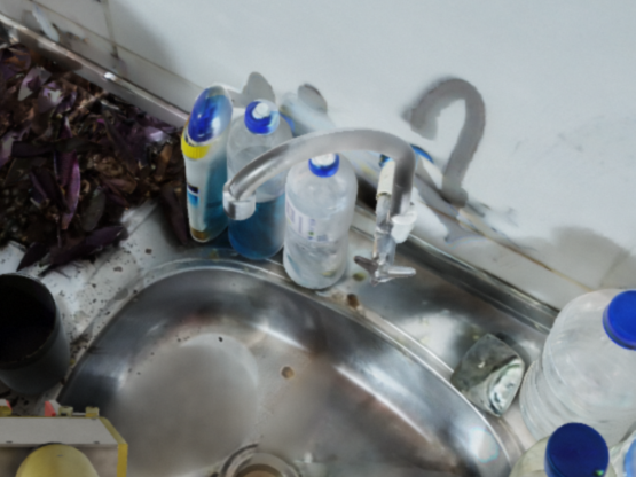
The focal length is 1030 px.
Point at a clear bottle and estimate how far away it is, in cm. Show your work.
Location: (319, 202)
Edge pixels: (286, 219), (351, 221)
Size in pixels = sqrt((351 - 286)**2 + (221 - 219)**2) = 65 px
Actual size ~ 6.0 cm
Depth = focal length * actual size / size in pixels = 1030 * 6.0 / 65 = 95.1 cm
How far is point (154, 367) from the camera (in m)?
1.144
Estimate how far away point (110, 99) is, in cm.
116.3
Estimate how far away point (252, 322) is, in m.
1.158
